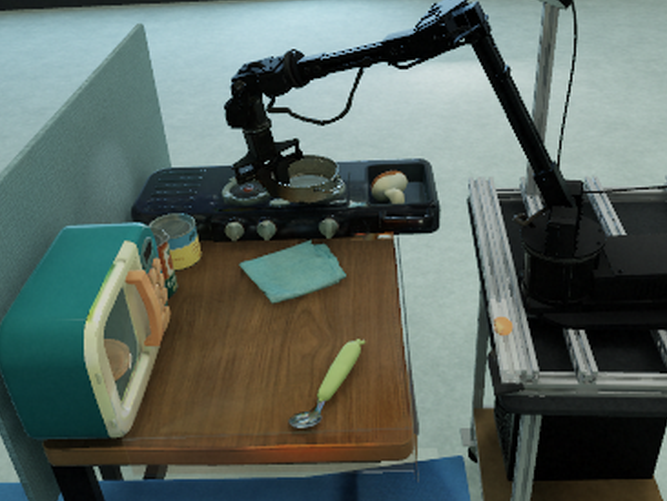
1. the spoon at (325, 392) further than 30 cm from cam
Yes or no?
yes
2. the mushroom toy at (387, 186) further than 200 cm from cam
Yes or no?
no
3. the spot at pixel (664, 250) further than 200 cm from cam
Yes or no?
no
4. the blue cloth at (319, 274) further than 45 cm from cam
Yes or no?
yes
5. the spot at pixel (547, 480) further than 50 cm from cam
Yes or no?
yes
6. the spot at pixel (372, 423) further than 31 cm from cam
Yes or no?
yes
